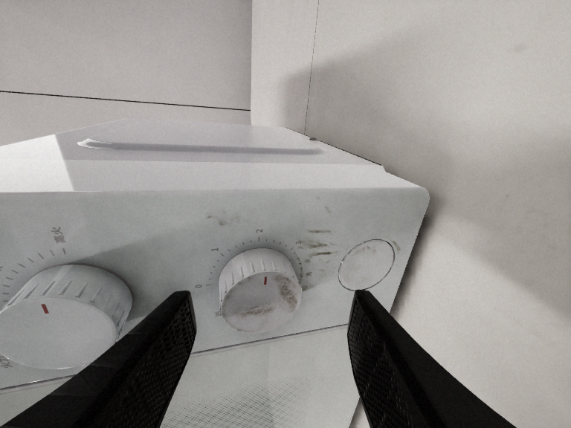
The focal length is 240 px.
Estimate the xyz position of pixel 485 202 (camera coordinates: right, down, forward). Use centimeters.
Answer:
(9.9, -0.6, 11.6)

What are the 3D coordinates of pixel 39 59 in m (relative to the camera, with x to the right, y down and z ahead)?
(-0.712, -0.447, 0.684)

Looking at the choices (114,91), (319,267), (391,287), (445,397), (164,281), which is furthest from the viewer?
(114,91)

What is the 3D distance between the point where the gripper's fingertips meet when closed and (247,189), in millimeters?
52

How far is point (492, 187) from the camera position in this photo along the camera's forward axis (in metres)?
0.113

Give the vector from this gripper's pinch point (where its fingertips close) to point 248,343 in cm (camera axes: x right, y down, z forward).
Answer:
(-1.6, 3.7, 4.5)

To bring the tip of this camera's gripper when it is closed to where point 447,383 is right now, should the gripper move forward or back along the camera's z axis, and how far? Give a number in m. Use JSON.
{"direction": "back", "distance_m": 0.042}

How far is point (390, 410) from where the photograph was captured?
2.46 inches

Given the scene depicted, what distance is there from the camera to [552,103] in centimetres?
9.2

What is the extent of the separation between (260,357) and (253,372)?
15 mm

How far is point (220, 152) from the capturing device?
0.166 meters

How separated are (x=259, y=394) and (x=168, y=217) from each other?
14.7 cm

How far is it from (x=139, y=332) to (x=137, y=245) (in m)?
0.040

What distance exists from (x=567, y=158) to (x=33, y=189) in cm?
19.5

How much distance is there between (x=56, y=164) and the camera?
0.112 metres

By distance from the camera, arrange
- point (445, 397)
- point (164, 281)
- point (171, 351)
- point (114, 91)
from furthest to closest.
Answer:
point (114, 91)
point (164, 281)
point (171, 351)
point (445, 397)

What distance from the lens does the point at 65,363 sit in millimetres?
92

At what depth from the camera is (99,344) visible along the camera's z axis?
9.3 centimetres

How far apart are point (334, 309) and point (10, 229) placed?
15.3 centimetres

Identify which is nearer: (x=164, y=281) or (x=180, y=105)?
(x=164, y=281)

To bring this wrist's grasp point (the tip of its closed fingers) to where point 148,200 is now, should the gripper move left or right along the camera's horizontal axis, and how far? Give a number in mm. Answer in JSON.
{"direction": "left", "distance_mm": 47}

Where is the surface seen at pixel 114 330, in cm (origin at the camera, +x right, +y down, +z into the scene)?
(-6.6, 4.5, 9.2)

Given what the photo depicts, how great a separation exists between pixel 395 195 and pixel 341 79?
0.176m

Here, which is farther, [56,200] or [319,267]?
[319,267]

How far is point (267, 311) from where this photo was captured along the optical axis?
0.359ft

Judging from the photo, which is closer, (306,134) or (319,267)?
(319,267)

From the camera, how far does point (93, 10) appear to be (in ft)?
2.189
